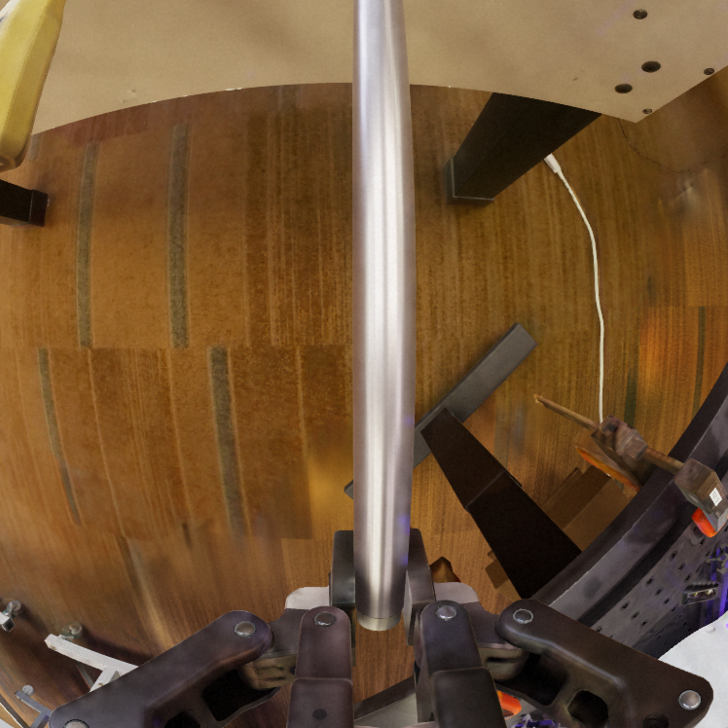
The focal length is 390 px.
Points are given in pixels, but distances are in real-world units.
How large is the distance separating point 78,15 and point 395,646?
61.83 inches

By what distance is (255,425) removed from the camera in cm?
94.3

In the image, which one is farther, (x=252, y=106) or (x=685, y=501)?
(x=252, y=106)

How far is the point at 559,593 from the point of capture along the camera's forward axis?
212 millimetres

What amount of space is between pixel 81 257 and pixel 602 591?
1.256 metres

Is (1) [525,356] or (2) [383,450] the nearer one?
(2) [383,450]

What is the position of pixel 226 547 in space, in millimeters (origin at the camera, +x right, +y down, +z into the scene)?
(-392, 544, 997)

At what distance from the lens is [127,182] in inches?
32.94

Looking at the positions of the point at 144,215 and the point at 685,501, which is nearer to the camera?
the point at 685,501

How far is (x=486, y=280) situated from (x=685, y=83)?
69.5 centimetres

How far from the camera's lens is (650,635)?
0.213m

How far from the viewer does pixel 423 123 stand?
0.842 meters

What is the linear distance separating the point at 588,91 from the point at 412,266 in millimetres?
392

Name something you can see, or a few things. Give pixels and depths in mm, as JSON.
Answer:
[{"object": "foosball stick", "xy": [379, 322], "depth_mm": 88}]

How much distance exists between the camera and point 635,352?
3.119ft

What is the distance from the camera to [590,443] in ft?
1.110

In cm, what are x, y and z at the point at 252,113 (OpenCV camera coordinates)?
(-29.2, -64.3, 82.3)

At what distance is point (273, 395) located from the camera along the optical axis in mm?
933
